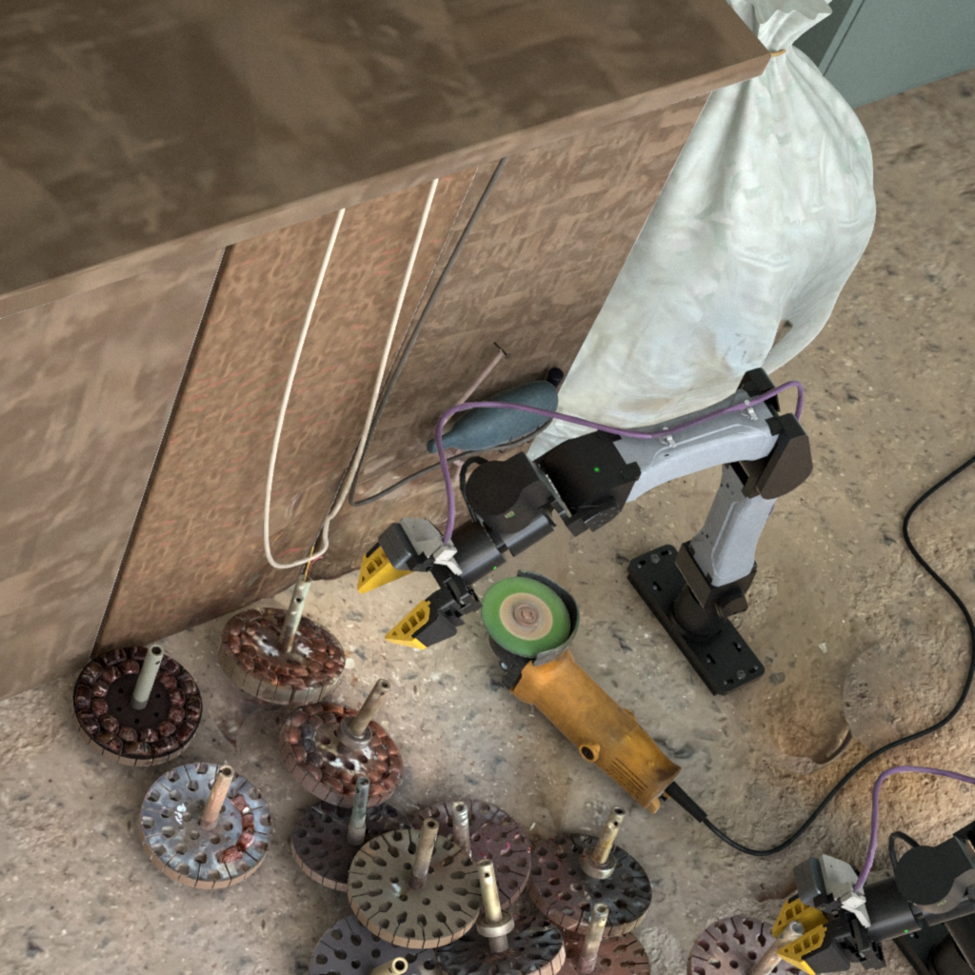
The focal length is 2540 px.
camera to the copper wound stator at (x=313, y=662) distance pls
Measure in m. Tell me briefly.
I'd estimate 2.76 m.
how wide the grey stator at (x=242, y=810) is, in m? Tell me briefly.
0.14 m, roughly.
